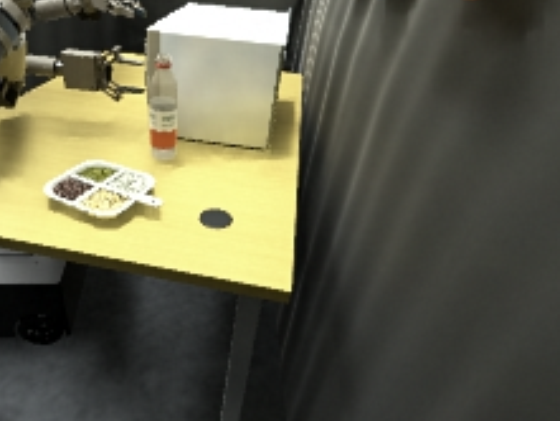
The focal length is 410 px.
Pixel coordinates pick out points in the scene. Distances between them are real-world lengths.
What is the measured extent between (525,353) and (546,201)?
0.105m

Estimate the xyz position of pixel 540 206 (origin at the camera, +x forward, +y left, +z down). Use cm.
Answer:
(32.9, -17.3, -0.2)

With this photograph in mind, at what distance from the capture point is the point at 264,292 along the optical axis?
605mm

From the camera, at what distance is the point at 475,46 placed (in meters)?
0.473

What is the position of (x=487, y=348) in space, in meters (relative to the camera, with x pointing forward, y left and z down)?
(0.354, -0.150, 0.108)

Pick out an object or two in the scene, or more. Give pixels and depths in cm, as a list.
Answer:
- clear bottle [158, 120]: 80.4 cm

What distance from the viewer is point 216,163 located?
89.0 cm

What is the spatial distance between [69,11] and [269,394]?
1.455 m

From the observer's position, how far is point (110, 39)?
6.154ft

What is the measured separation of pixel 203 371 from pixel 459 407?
106.6 cm

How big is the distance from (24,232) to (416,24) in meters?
0.670

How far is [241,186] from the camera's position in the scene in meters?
0.826

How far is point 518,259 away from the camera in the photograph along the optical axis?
339mm

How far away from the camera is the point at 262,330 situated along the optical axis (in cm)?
147.7

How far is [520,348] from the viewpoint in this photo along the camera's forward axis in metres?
0.312
